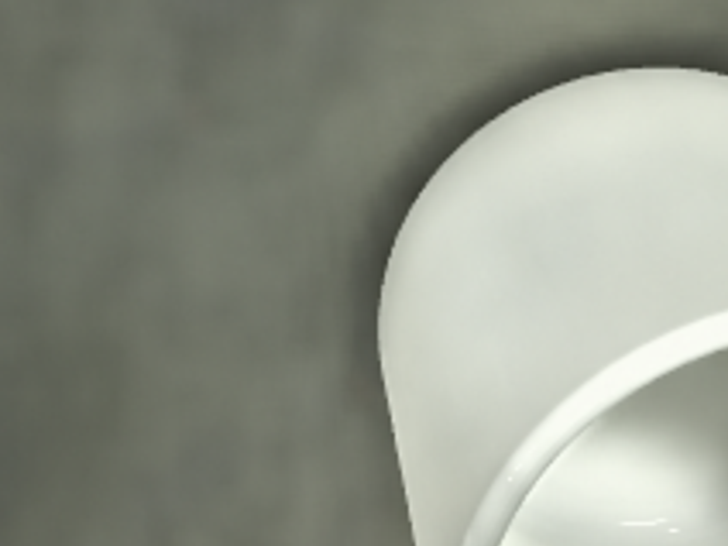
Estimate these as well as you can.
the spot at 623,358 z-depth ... 21.4 centimetres
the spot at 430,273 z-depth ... 28.2 centimetres
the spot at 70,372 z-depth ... 32.5 centimetres
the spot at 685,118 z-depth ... 27.7 centimetres
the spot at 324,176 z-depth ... 31.4 centimetres
